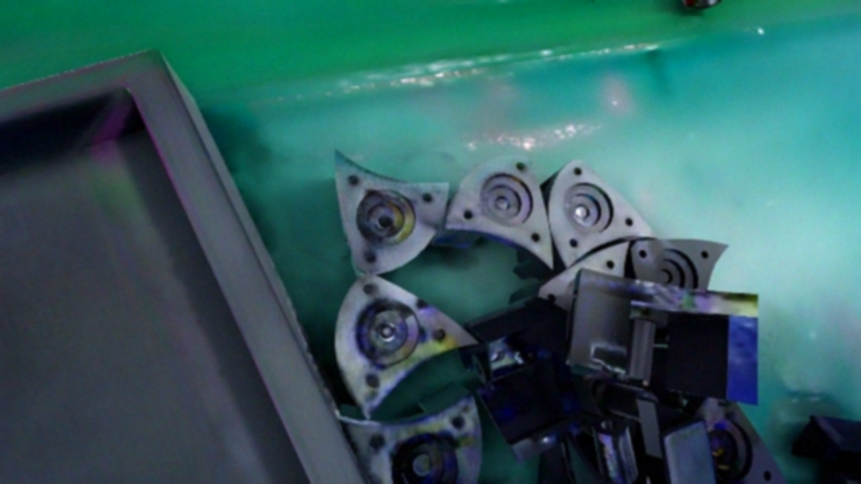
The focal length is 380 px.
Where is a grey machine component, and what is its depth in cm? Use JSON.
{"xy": [474, 211], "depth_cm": 20.6}
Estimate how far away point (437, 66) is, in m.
0.271
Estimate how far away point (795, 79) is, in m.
0.336
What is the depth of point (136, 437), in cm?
18.2
